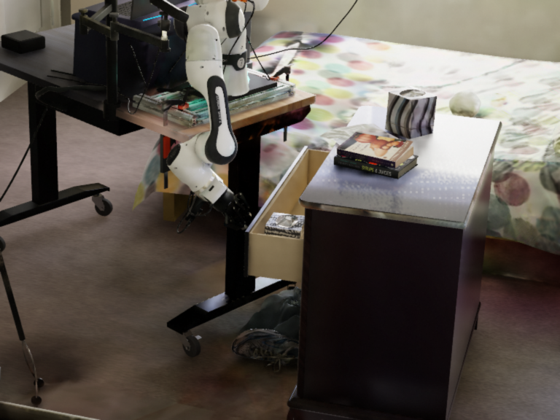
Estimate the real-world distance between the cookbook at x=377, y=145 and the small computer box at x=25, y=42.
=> 1.55m
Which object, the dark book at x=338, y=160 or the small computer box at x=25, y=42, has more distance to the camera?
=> the small computer box
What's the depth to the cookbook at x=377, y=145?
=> 4.39m
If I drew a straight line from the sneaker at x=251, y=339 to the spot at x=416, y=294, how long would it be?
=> 0.83m
